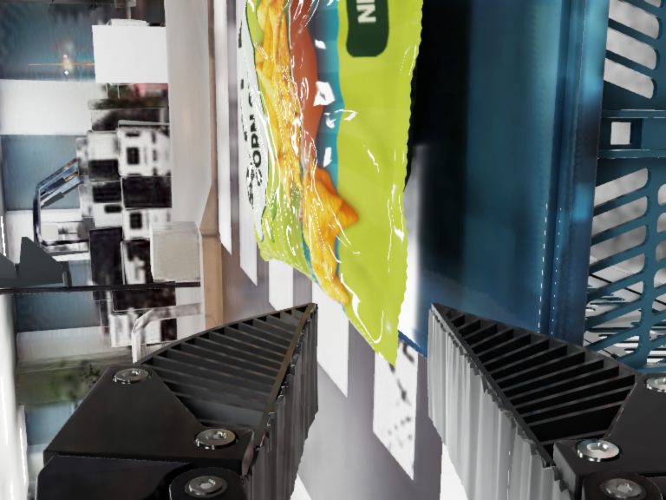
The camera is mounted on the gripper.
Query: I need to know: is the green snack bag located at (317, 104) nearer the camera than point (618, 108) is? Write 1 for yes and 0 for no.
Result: 0
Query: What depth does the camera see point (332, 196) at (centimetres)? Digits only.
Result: 28.2
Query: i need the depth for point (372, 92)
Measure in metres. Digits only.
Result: 0.264
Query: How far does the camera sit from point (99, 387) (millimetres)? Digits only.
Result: 111
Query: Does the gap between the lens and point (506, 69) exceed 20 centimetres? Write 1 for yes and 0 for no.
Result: 1
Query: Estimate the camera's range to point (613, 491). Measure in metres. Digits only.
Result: 0.083
